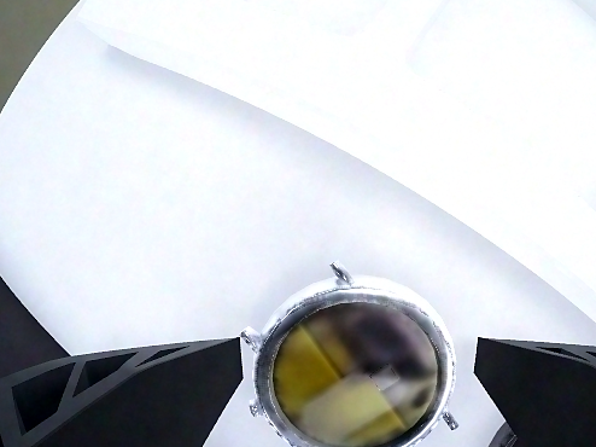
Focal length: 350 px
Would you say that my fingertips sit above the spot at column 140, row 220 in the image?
no
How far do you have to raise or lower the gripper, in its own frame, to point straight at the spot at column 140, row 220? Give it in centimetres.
up by 4.2
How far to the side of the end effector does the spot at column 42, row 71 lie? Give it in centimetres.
left by 11.7
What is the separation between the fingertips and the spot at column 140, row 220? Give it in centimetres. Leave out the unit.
7.7
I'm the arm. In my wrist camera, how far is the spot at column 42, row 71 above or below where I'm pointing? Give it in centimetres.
up by 10.4
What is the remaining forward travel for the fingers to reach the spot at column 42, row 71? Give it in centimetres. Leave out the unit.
1.1
